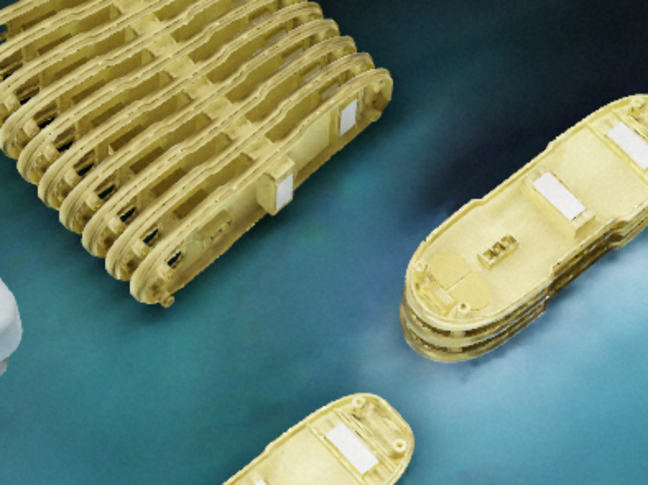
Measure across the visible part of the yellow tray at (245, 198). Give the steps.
True size ≈ 9.8 cm
Edges: (135, 297), (389, 77)
Size in the image = √((389 - 135)² + (297 - 77)²) = 336 px
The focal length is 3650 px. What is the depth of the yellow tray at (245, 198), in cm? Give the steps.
Depth = focal length × true size / size in the image = 3650 × 9.8 / 336 = 106.5 cm
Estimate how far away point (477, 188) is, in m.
1.052
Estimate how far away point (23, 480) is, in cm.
101.1
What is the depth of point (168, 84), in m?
1.035
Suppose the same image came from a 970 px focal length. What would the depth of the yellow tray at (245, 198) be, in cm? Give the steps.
Depth = focal length × true size / size in the image = 970 × 9.8 / 336 = 28.3 cm
